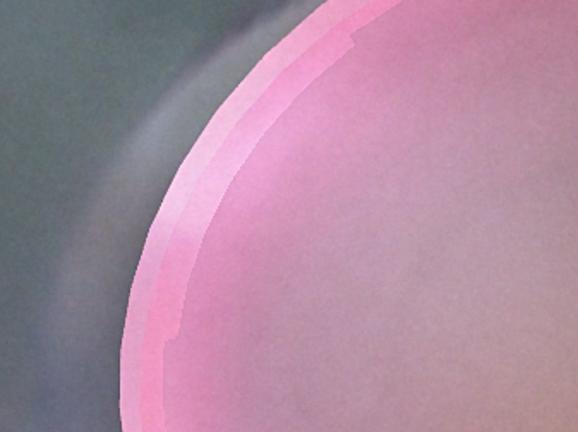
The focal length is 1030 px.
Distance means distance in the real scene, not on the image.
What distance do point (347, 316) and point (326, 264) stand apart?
0.01m

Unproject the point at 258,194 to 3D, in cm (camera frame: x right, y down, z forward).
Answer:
(-0.6, -0.4, 20.2)

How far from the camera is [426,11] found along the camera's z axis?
18.6cm

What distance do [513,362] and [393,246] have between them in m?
0.04

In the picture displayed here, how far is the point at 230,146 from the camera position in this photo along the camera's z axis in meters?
0.19

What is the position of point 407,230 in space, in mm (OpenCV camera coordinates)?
(25, 3, 220)

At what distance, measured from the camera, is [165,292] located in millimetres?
197

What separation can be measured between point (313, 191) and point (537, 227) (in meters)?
0.05

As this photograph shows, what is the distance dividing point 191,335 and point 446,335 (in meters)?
0.06

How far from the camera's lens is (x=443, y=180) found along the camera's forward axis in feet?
0.71

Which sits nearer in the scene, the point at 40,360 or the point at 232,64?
the point at 232,64

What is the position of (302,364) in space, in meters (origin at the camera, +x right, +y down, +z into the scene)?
(0.003, 0.033, 0.226)

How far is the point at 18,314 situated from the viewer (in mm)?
236

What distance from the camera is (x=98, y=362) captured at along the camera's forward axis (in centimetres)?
23.9

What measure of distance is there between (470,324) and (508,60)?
6.0 cm

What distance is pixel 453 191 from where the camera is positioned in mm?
217

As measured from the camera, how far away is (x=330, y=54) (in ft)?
0.61

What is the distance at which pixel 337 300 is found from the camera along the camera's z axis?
0.22 meters

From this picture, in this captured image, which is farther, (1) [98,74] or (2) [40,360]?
(2) [40,360]

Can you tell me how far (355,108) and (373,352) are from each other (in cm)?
5.9
